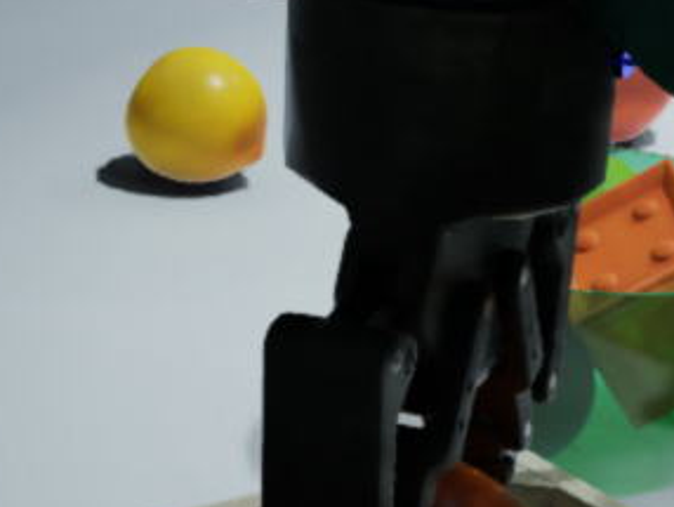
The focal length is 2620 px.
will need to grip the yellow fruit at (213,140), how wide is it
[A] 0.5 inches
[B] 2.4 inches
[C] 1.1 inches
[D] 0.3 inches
[B] 2.4 inches
